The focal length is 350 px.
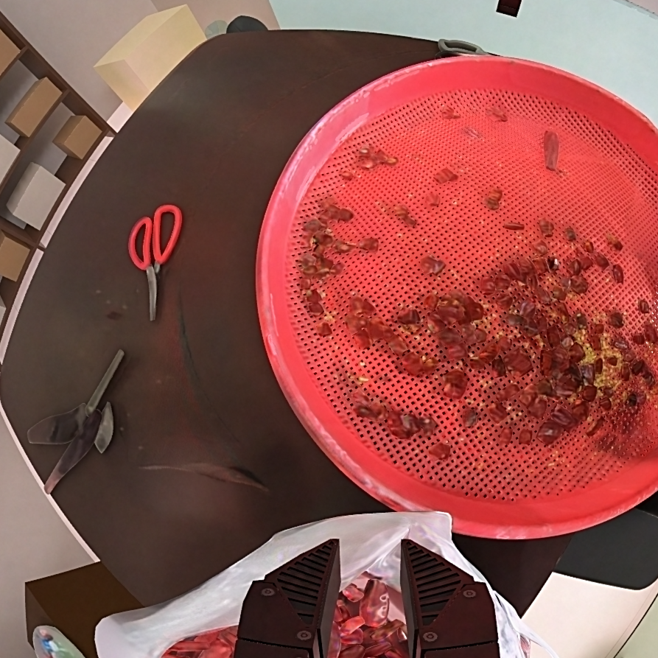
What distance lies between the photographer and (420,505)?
233mm

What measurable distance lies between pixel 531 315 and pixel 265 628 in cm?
30.9

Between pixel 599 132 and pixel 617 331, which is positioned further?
pixel 599 132

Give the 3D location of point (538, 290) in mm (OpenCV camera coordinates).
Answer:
(199, -36, 292)

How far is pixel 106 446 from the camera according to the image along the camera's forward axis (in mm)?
397

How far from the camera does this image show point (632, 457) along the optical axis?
8.72 inches

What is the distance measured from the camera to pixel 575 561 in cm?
52.4

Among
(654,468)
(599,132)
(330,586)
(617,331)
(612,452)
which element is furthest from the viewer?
(599,132)

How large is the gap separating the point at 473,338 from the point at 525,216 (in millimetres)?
148

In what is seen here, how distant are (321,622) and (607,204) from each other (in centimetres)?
44.4

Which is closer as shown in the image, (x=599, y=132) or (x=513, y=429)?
(x=513, y=429)

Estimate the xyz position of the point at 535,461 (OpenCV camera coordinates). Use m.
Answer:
(0.184, 0.124, 0.264)

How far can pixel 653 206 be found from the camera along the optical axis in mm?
272

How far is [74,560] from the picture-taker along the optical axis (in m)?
1.134

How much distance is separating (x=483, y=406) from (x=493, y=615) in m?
0.226

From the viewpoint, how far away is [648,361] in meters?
0.244

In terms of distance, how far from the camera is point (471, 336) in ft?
0.966
